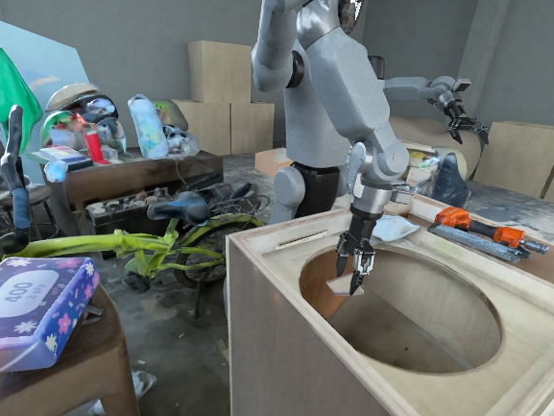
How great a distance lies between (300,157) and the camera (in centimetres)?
99.7

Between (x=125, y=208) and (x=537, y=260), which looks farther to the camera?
(x=125, y=208)

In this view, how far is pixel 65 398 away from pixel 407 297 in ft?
3.066

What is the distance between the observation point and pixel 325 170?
101.8 cm

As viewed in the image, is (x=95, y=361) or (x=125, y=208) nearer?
(x=95, y=361)

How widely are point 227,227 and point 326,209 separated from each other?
0.561 meters

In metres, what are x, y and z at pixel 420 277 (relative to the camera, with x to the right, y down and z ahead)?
(0.419, 0.203, 0.865)

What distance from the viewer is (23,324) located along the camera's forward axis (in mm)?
561

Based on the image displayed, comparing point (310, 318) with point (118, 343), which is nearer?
point (310, 318)

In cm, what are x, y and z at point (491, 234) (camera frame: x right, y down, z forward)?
(56.5, 7.2, 78.4)

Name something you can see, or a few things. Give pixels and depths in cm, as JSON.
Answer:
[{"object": "wooden block", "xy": [339, 283], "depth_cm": 69.1}, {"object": "yellow green bicycle", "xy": [187, 205], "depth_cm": 124.2}, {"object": "orange nail gun", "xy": [460, 225], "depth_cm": 82.4}, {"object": "floral package", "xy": [33, 292], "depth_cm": 63.5}]

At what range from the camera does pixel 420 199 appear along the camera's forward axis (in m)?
1.053

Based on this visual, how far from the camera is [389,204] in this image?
38.96 inches

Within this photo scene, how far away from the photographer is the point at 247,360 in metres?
0.754

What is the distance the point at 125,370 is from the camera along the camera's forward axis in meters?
0.739

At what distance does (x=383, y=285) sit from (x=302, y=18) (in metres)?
0.820

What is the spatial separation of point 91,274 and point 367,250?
0.680 metres

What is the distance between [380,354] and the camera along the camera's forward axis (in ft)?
3.007
